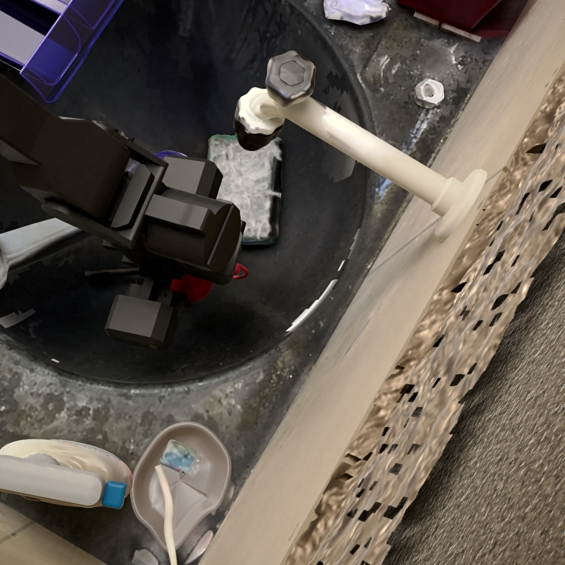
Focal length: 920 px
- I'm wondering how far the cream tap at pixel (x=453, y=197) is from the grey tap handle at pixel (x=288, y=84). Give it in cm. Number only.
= 12.5
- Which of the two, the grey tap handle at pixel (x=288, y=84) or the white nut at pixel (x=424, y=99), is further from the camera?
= white nut
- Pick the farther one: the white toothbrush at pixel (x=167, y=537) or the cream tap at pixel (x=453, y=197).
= white toothbrush
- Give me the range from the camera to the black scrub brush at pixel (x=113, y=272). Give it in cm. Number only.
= 100.1
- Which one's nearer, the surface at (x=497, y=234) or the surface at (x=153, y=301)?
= surface at (x=497, y=234)
